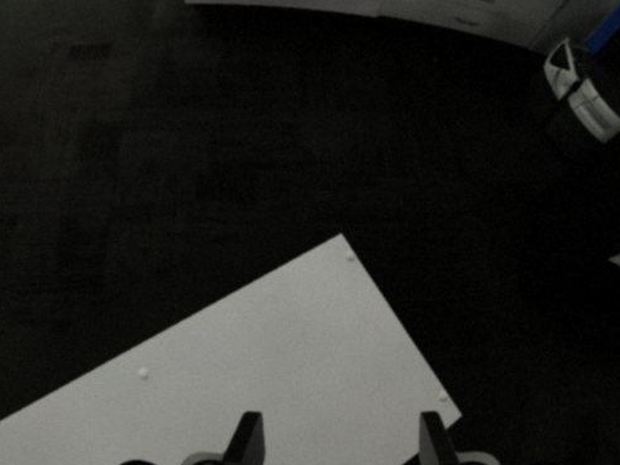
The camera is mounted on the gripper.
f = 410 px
<question>Distance, please: fingertips to the point at (x=379, y=403). Report lengths in cm.</question>
<answer>I estimate 36.0cm.</answer>
<question>on the wrist cam picture how far up or down is the point at (x=100, y=443) from where the fingers aim
Report lengths in cm.</question>
<answer>It's 18.1cm down.</answer>
<question>Which way is the point at (x=100, y=443) from the gripper, left or right?</question>
<answer>Going by the photo, left.</answer>
<question>How far in the gripper's pointing direction does the point at (x=100, y=443) lie beyond the fingertips, in cm?</question>
<answer>22.1cm more.</answer>
